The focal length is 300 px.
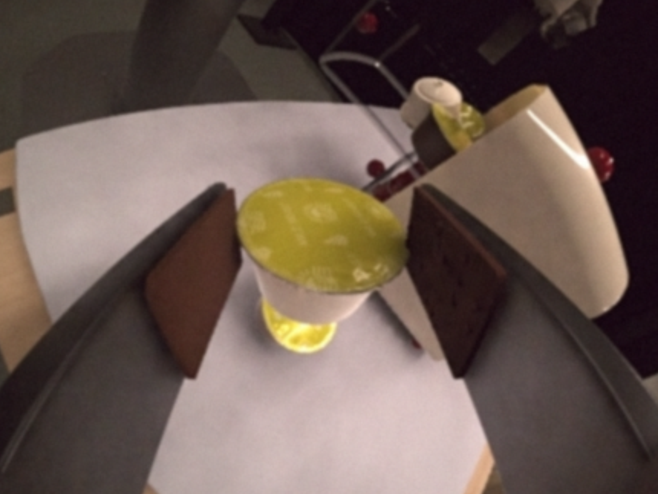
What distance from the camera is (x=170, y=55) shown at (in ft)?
1.163

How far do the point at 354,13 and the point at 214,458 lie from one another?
207.1 centimetres

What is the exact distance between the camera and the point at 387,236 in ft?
0.293

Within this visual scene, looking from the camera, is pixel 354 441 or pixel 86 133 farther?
pixel 354 441

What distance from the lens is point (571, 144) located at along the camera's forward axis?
12.8 cm

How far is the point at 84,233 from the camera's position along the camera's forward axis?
13.4 cm

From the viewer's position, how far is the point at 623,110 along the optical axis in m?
0.872

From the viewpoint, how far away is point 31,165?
4.63 inches

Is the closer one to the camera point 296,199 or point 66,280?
point 296,199

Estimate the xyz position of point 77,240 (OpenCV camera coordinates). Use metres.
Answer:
(-0.146, -0.003, 0.130)

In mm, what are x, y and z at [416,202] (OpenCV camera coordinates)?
(24, -12, 79)

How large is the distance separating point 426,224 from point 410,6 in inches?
70.43

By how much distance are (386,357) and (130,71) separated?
579 mm

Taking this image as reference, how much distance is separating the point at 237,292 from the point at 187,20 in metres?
0.404

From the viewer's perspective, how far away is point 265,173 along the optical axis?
0.805 ft

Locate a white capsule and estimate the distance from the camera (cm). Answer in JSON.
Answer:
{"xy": [286, 237], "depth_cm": 7.9}

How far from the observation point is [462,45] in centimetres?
115.1

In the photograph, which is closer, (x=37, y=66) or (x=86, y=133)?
(x=86, y=133)
